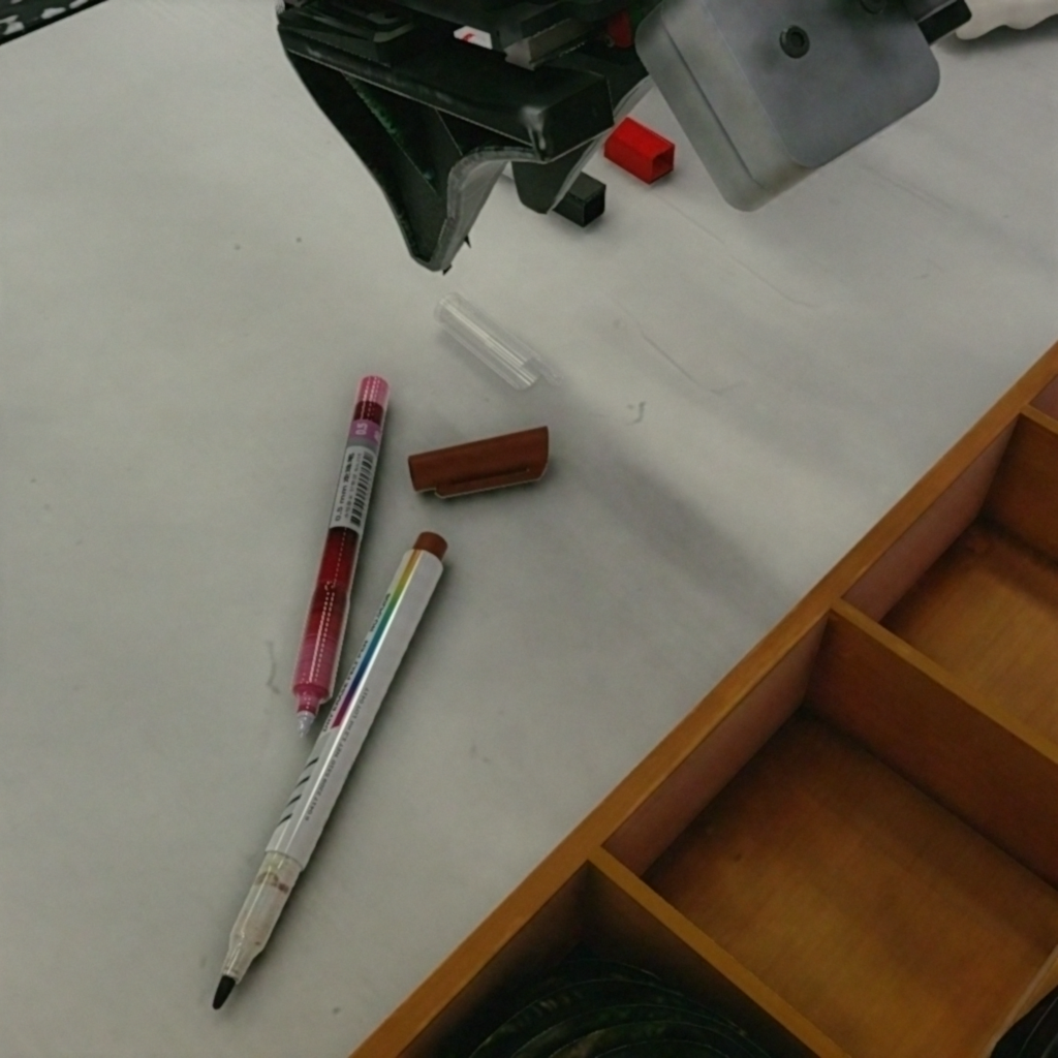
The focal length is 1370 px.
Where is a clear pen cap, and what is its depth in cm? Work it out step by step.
Location: (454, 318)
Endpoints: (440, 299), (536, 379)
Size in the image = sqrt((536 - 440)^2 + (379 - 299)^2) = 125 px
Actual size: about 4.0 cm
Distance = focal length * actual size / size in the image = 1370 * 4.0 / 125 = 43.8 cm
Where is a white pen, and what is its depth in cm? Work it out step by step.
Location: (382, 657)
Endpoints: (214, 1009), (437, 534)
Size in the image = sqrt((437 - 214)^2 + (1009 - 534)^2) = 525 px
Actual size: about 13.4 cm
Distance = focal length * actual size / size in the image = 1370 * 13.4 / 525 = 35.0 cm
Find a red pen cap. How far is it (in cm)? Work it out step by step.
Location: (622, 144)
Endpoints: (629, 172), (653, 131)
Size in the image = sqrt((653 - 629)^2 + (172 - 131)^2) = 48 px
Actual size: about 1.6 cm
Distance = focal length * actual size / size in the image = 1370 * 1.6 / 48 = 45.7 cm
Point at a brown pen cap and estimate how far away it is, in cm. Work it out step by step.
Location: (457, 465)
Endpoints: (411, 481), (548, 451)
Size in the image = sqrt((548 - 411)^2 + (481 - 451)^2) = 140 px
Actual size: about 4.0 cm
Distance = focal length * actual size / size in the image = 1370 * 4.0 / 140 = 39.1 cm
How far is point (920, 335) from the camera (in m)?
0.441
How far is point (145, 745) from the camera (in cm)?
34.8
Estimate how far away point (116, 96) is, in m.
0.520
